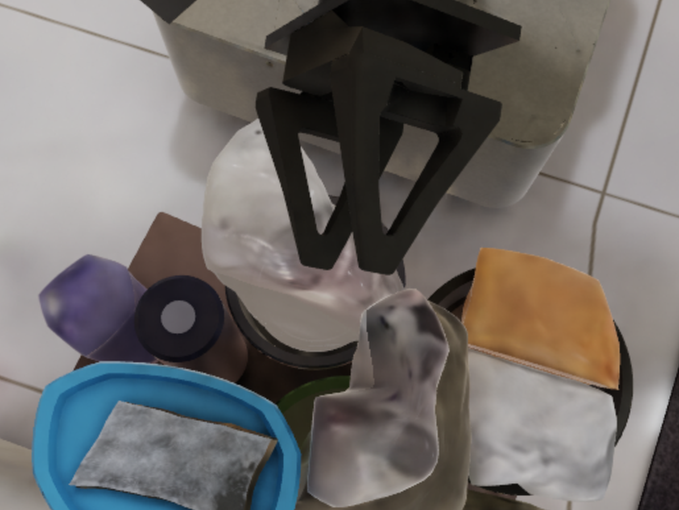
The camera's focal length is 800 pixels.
### The grey rectangular sheet at (162, 453) and the spot at (637, 16): which one is nearer to the camera?
The grey rectangular sheet at (162, 453).

### I need to know: is the spot at (582, 457) nearer the camera than the spot at (373, 15) is? Return a boolean.
False

### How much extra depth does the spot at (626, 428) have over the spot at (252, 463)?
Approximately 22.3 inches.

### From the viewpoint of this shot, is the spot at (318, 264) under 7 inches away? Return a boolean.
False

### Estimate the real-world distance between the grey rectangular sheet at (162, 453) and the spot at (318, 264).
Approximately 7.1 inches.

### How far apart are the spot at (252, 463) and the spot at (637, 16) in real space, point to point?
Approximately 40.0 inches.

### What's the as-the-crow-flies distance from the spot at (582, 457) to the spot at (373, 15)?
Approximately 16.6 inches.

### please estimate depth for the spot at (302, 210)
Approximately 13.7 inches.

